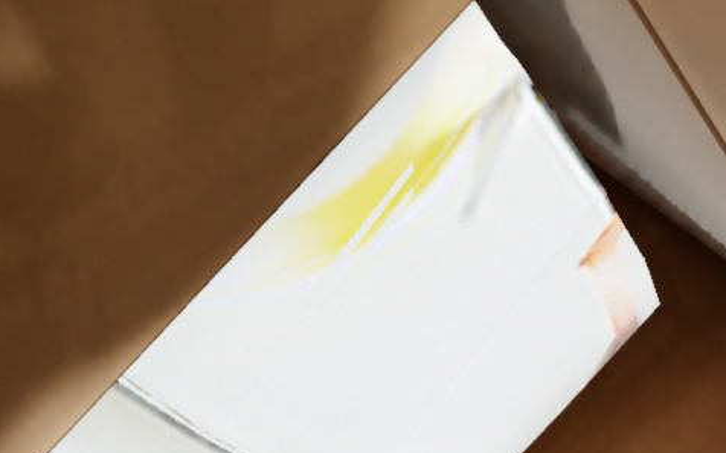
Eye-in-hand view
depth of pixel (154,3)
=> approx. 0.18 m
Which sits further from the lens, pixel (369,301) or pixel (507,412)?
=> pixel (507,412)
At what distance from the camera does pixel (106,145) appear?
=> approx. 0.20 m
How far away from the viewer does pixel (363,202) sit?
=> approx. 0.28 m
